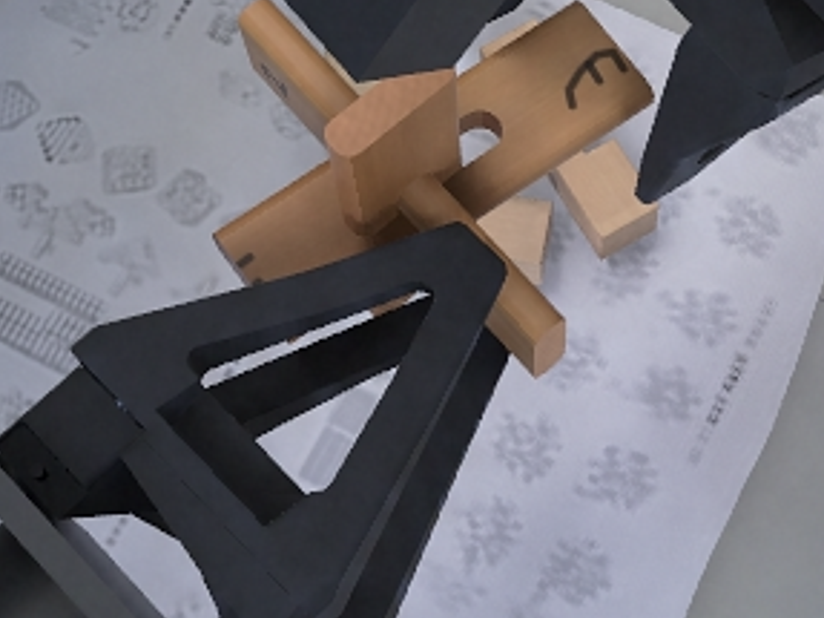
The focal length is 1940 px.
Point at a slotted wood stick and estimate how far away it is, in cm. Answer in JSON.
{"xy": [386, 136], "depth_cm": 35.3}
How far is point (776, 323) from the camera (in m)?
0.564
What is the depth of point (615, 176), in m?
0.558
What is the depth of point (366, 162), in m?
0.356
